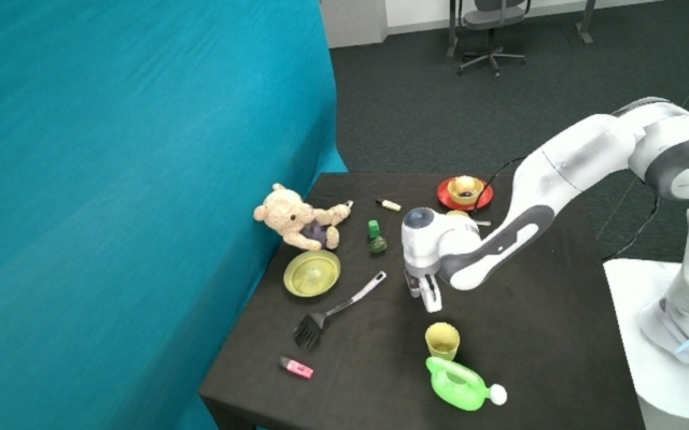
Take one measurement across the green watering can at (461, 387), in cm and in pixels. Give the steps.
Real size ≈ 8.4 cm
Edge pixels: (453, 405), (471, 369)
Size in the image = sqrt((471 - 453)^2 + (405 - 369)^2) = 40 px
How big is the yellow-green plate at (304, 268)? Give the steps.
Real size ≈ 19.0 cm
Edge pixels: (285, 286), (338, 260)
Size in the image = sqrt((338 - 285)^2 + (286 - 260)^2) = 59 px
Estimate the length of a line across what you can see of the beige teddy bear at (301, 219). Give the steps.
Real size ≈ 26.4 cm
Edge pixels: (255, 209), (334, 227)
Size in the image = sqrt((334 - 255)^2 + (227 - 209)^2) = 81 px
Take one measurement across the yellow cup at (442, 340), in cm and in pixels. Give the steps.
Real size ≈ 8.1 cm
Edge pixels: (425, 335), (458, 346)
Size in the image = sqrt((458 - 425)^2 + (346 - 335)^2) = 35 px
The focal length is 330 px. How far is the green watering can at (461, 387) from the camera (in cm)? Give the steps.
Depth = focal length * real size / size in the image = 330 * 8.4 / 40 = 69.3 cm
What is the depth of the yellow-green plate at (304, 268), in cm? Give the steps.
Depth = focal length * real size / size in the image = 330 * 19.0 / 59 = 106.3 cm
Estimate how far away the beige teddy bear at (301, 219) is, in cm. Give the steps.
Depth = focal length * real size / size in the image = 330 * 26.4 / 81 = 107.6 cm
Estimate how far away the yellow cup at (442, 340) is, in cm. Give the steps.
Depth = focal length * real size / size in the image = 330 * 8.1 / 35 = 76.4 cm
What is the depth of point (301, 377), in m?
0.85
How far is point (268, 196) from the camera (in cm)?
105.8
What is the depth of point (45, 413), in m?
0.52
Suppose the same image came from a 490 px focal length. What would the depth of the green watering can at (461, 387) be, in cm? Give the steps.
Depth = focal length * real size / size in the image = 490 * 8.4 / 40 = 102.9 cm
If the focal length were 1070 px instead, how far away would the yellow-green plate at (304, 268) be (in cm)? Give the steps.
Depth = focal length * real size / size in the image = 1070 * 19.0 / 59 = 344.6 cm
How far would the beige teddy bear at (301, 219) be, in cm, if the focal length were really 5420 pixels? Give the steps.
Depth = focal length * real size / size in the image = 5420 * 26.4 / 81 = 1766.5 cm
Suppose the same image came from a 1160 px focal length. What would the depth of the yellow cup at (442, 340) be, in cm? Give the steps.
Depth = focal length * real size / size in the image = 1160 * 8.1 / 35 = 268.5 cm
